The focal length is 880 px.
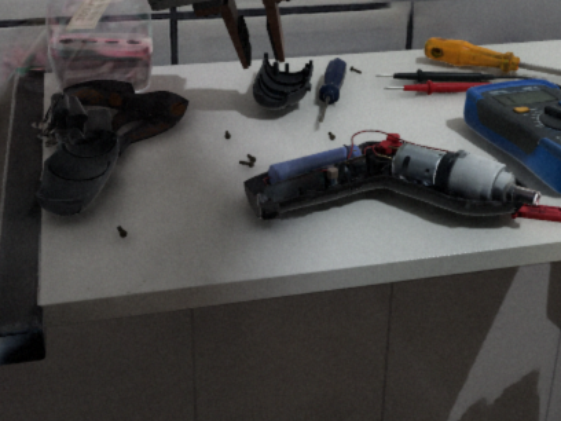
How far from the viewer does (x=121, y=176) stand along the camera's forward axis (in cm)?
63.0

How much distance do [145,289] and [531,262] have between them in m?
0.24

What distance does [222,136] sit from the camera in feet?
2.28

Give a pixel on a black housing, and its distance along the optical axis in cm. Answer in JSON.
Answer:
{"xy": [278, 83], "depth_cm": 79.1}

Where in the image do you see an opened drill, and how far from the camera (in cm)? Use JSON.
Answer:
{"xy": [279, 189], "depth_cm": 57.2}

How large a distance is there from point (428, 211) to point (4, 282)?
271 mm

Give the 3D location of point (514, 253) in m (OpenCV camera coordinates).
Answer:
(0.146, 0.027, 0.553)

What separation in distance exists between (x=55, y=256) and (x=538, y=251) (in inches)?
11.70

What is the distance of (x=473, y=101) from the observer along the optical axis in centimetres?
69.2

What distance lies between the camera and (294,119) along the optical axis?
72.7cm

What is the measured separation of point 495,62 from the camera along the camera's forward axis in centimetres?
82.4

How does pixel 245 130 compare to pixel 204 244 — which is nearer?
pixel 204 244

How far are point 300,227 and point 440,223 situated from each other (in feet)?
0.30

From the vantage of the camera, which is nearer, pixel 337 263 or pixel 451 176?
pixel 337 263

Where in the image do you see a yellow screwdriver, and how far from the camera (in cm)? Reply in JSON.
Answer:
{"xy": [443, 50], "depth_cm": 83.6}

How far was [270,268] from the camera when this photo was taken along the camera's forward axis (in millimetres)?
525

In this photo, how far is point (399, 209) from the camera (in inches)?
23.27

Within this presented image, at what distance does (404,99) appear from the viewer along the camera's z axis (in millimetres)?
768

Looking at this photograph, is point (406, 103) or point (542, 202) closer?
point (542, 202)

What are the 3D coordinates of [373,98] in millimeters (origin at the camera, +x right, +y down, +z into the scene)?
(81, -98, 770)
